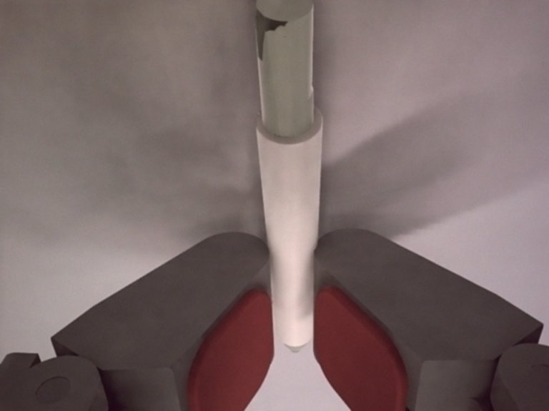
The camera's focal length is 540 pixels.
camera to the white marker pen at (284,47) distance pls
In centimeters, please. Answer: 8 cm
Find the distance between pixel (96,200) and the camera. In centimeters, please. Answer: 14 cm
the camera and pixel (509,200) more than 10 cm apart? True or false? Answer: true
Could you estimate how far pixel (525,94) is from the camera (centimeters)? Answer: 12 cm
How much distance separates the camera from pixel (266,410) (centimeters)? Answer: 30 cm
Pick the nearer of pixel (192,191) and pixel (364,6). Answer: pixel (364,6)
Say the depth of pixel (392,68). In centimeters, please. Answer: 11 cm
